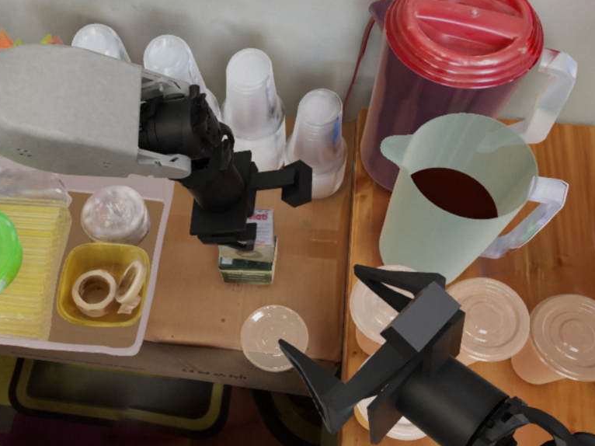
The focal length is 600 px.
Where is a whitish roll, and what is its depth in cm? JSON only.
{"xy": [127, 300], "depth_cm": 82.3}
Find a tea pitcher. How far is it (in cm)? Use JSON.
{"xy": [472, 174], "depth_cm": 73.5}
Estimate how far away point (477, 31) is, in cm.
64.2
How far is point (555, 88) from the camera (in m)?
0.674
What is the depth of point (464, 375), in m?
0.418
